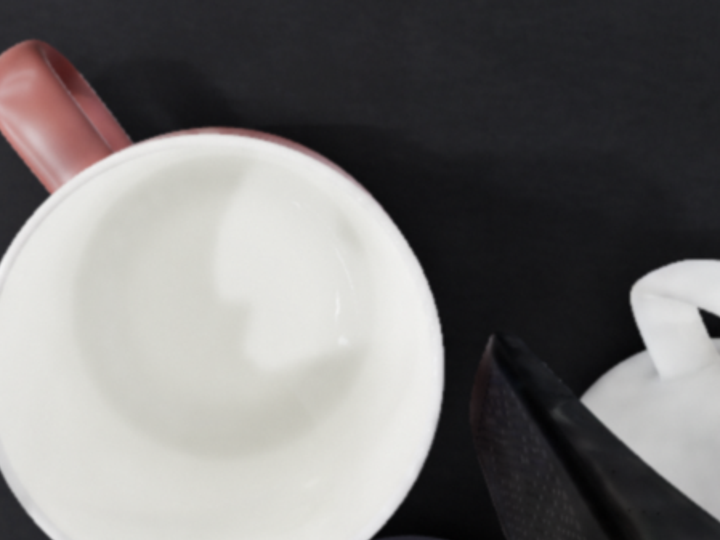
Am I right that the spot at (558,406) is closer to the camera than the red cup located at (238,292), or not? yes
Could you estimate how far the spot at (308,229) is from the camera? It's about 20.1 cm away.
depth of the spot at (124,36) Somewhere near 19.3 cm.
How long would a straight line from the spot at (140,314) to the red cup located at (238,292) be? roughly 2.9 cm
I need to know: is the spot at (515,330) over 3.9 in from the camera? yes
